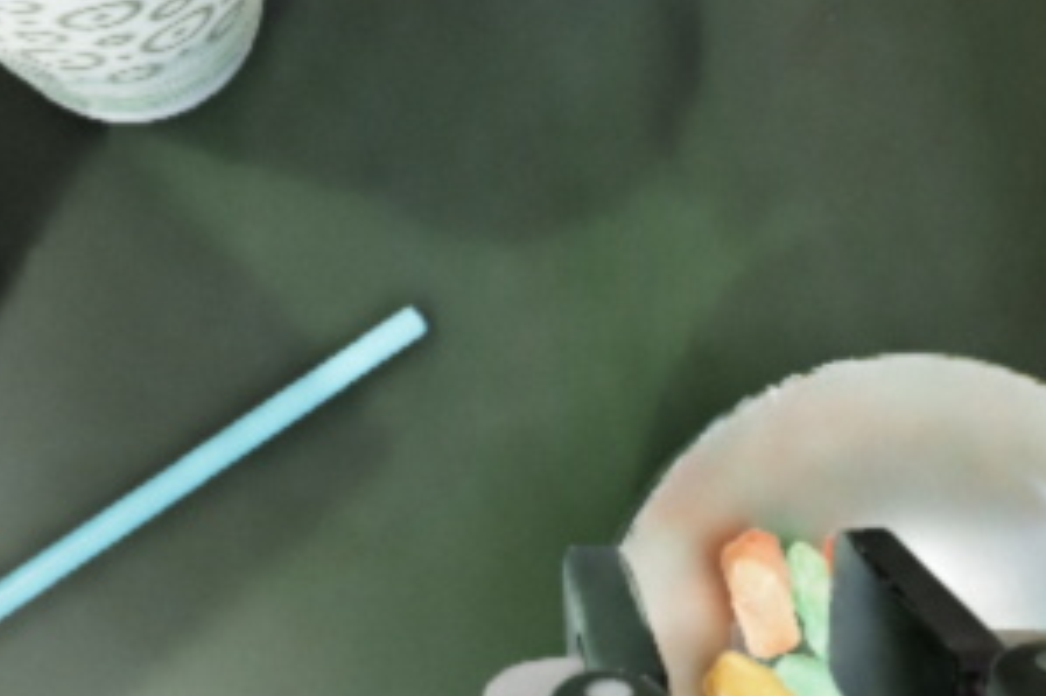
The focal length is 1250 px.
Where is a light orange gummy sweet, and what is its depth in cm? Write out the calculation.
Location: (774, 620)
Opposite edges: (745, 532), (782, 653)
Apparent size = √((782 − 745)² + (653 − 532)²) = 127 px
True size ≈ 3.0 cm
Distance from the camera = focal length × true size ÷ apparent size = 1250 × 3.0 ÷ 127 = 29.5 cm
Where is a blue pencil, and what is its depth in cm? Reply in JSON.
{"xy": [8, 596], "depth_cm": 27.6}
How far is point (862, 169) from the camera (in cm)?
29.4
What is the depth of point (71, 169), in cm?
28.3
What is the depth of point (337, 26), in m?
0.286
